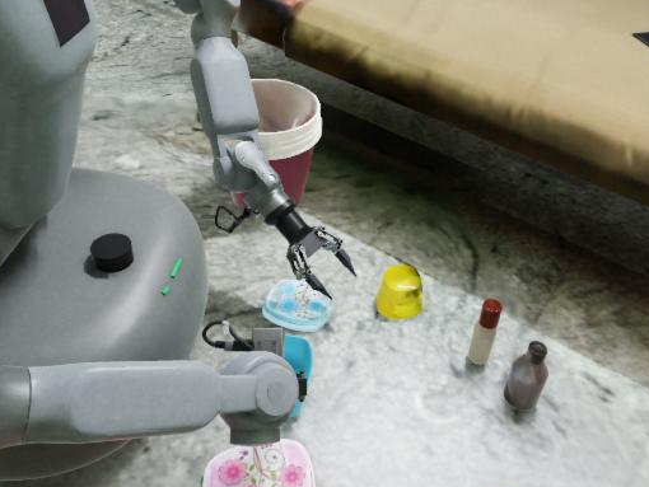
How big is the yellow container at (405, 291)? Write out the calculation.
True size ≈ 11.3 cm
Opposite edges: (399, 264), (399, 319)
Size in the image = 319 − 264 = 55 px
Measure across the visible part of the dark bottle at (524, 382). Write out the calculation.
True size ≈ 6.4 cm
Opposite edges: (508, 376), (541, 390)
Size in the image = √((541 − 508)² + (390 − 376)²) = 36 px
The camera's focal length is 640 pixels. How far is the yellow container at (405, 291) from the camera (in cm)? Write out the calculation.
Distance = focal length × true size / size in the image = 640 × 11.3 / 55 = 131.5 cm
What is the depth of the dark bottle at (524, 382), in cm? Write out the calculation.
Distance = focal length × true size / size in the image = 640 × 6.4 / 36 = 113.8 cm
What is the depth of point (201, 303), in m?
1.148
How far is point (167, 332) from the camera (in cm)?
100.2
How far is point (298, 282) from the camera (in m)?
1.353
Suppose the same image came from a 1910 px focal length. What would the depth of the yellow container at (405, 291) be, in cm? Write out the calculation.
Distance = focal length × true size / size in the image = 1910 × 11.3 / 55 = 392.4 cm
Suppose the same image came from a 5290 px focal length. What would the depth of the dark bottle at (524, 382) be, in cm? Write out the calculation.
Distance = focal length × true size / size in the image = 5290 × 6.4 / 36 = 940.4 cm
